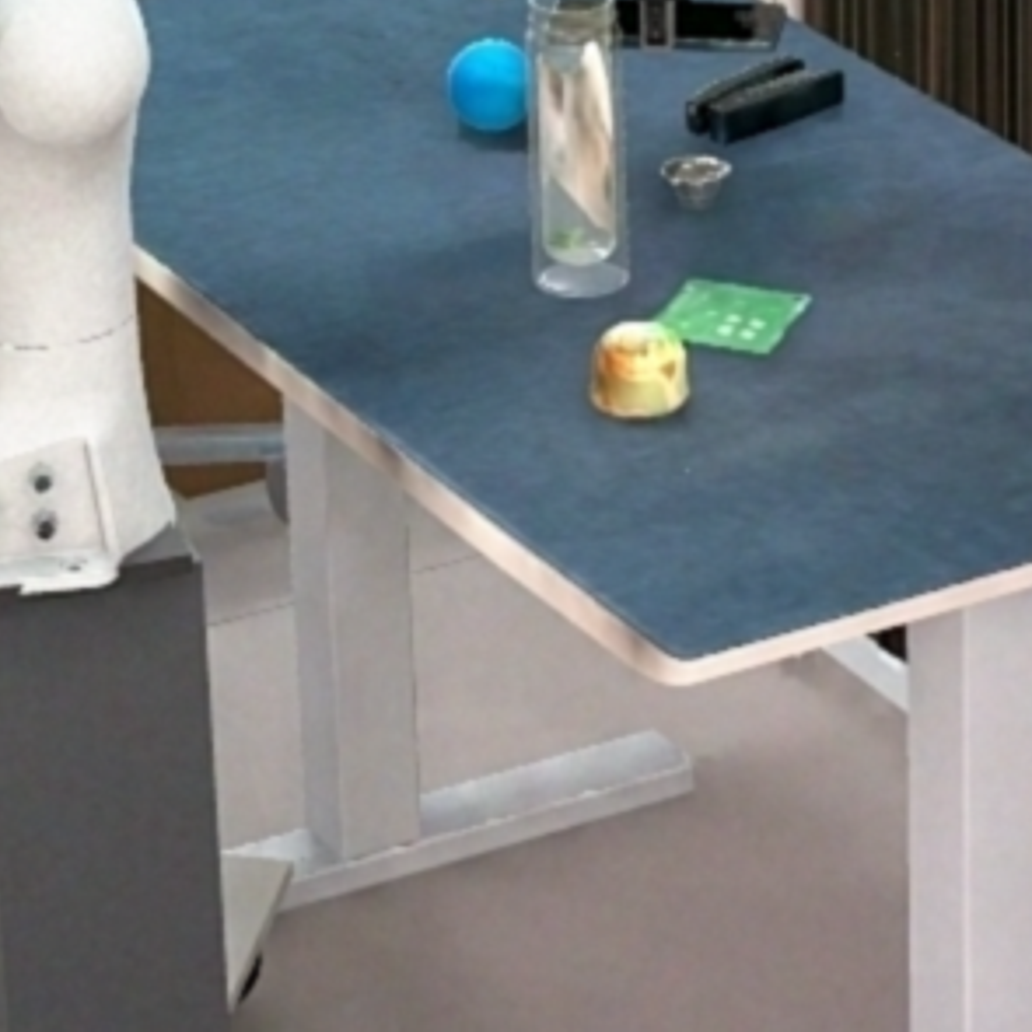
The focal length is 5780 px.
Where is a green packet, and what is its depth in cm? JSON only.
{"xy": [750, 306], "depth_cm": 378.0}
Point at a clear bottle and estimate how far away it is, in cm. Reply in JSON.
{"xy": [561, 155], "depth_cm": 377.6}
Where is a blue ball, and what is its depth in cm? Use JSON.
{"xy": [484, 82], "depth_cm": 405.5}
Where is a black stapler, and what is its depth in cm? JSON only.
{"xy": [753, 103], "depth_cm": 405.7}
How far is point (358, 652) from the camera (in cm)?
447.3
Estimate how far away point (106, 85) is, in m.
3.283
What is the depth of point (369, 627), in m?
4.471
